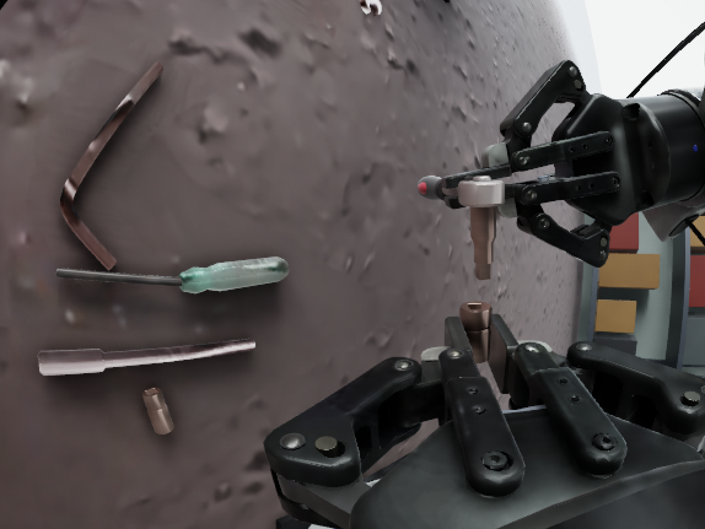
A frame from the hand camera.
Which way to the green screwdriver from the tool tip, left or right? left
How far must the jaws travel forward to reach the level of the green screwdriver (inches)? 0.6 in
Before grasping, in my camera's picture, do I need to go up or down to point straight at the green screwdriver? up
